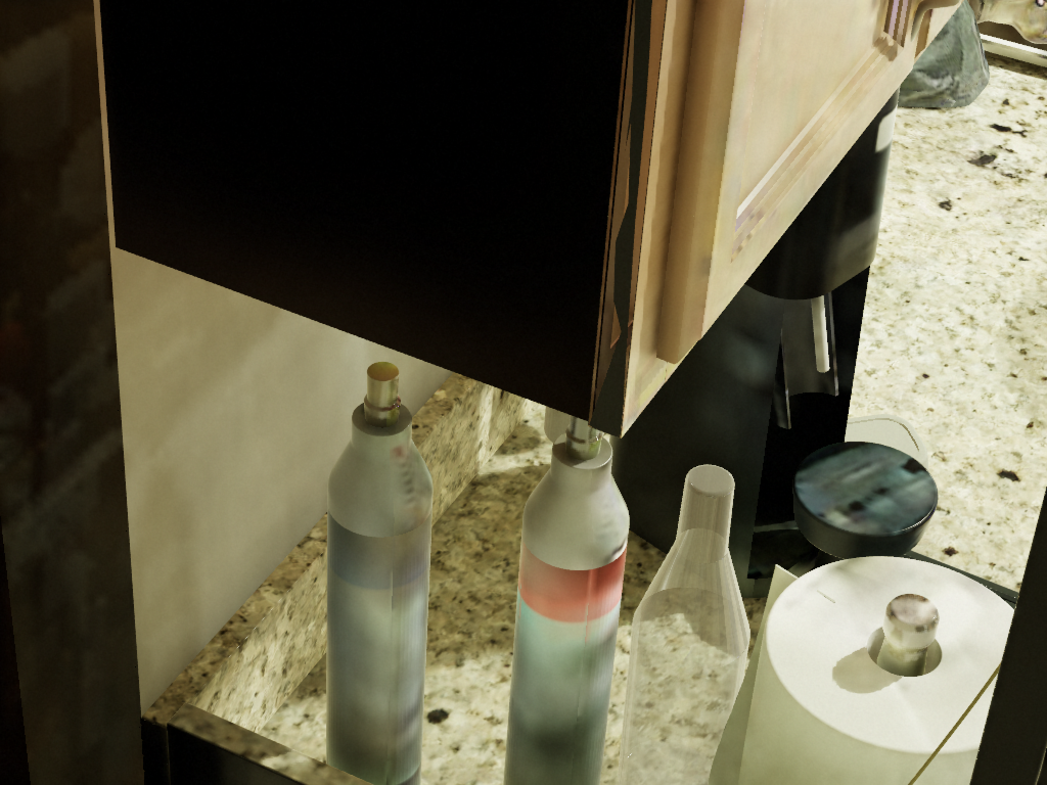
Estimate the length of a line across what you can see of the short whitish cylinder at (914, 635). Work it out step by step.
Real span ≈ 2.8 cm
Edge pixels: (883, 629), (933, 640)
Apparent span = √((933 − 883)² + (640 − 629)²) = 51 px
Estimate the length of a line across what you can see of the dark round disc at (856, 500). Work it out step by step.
Real span ≈ 10.9 cm
Edge pixels: (793, 510), (937, 489)
Apparent span = √((937 − 793)² + (510 − 489)²) = 146 px
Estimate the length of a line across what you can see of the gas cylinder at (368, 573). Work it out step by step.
Real span ≈ 6.3 cm
Edge pixels: (327, 573), (429, 573)
Apparent span = 429 − 327 = 102 px
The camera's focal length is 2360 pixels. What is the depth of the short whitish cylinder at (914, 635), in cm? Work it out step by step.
Depth = focal length × real span / apparent span = 2360 × 2.8 / 51 = 129.6 cm
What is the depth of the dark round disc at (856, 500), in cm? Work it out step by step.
Depth = focal length × real span / apparent span = 2360 × 10.9 / 146 = 176.2 cm
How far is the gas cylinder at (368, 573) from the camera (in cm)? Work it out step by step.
Depth = focal length × real span / apparent span = 2360 × 6.3 / 102 = 145.8 cm
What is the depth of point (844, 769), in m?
1.293
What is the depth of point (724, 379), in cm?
168.6
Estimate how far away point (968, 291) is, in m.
2.116
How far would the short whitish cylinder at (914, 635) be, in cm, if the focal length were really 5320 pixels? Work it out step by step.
Depth = focal length × real span / apparent span = 5320 × 2.8 / 51 = 292.1 cm
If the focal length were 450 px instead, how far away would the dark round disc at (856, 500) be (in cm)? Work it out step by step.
Depth = focal length × real span / apparent span = 450 × 10.9 / 146 = 33.6 cm
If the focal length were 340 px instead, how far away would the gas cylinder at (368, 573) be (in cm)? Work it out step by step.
Depth = focal length × real span / apparent span = 340 × 6.3 / 102 = 21.0 cm
